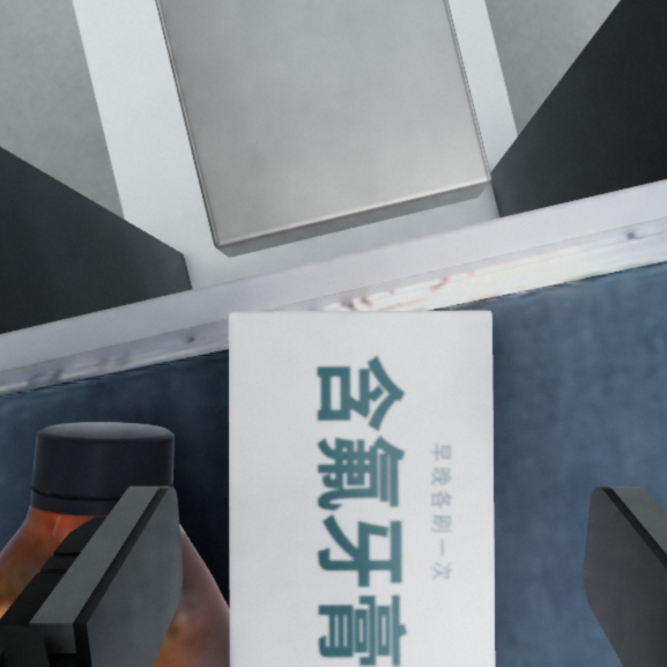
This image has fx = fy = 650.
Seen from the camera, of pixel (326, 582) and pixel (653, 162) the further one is pixel (653, 162).
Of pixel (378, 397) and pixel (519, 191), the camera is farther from pixel (519, 191).
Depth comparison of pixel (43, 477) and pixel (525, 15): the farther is pixel (525, 15).
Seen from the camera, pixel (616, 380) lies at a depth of 183 millimeters.
